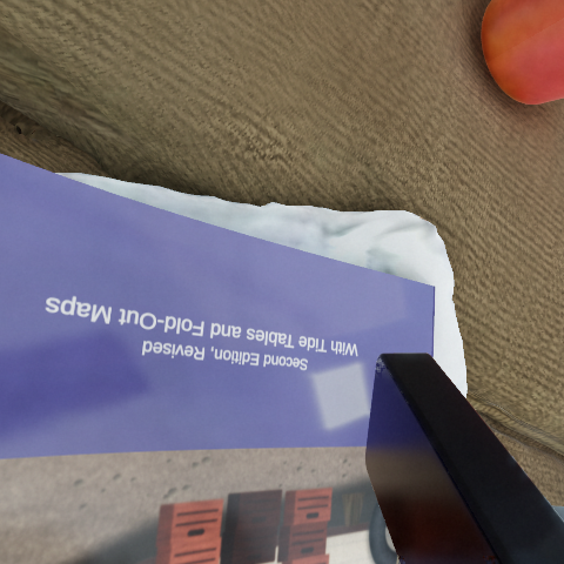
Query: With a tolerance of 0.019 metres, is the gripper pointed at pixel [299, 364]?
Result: no
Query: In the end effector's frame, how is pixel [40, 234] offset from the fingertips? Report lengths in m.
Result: left by 0.016 metres, up by 0.022 metres, forward by 0.010 metres
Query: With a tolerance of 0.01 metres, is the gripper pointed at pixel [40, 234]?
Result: no
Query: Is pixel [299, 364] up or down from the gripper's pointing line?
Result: down
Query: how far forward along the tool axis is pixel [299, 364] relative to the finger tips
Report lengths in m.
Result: 0.035 metres
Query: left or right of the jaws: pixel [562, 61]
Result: right
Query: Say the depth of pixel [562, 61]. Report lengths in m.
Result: 0.183 metres
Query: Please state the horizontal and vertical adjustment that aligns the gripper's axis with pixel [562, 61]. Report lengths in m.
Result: right by 0.150 metres, up by 0.064 metres
